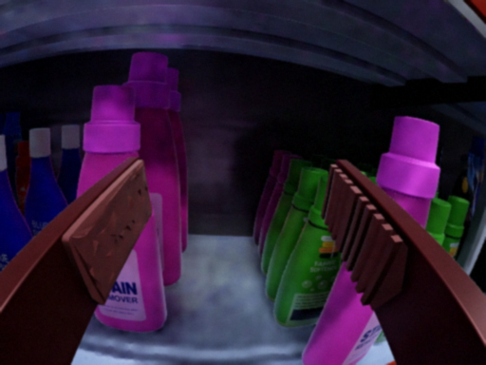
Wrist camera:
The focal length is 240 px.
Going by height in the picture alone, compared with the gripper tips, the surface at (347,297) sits lower.
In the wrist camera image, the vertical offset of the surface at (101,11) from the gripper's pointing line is 5.0 inches up.
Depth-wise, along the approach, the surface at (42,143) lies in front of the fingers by 5.3 inches.
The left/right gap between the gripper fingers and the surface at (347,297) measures 2.9 inches to the right.
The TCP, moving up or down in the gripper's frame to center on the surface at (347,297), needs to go 3.8 inches down.
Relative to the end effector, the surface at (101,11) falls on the left.
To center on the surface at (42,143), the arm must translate left.
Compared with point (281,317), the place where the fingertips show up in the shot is higher.
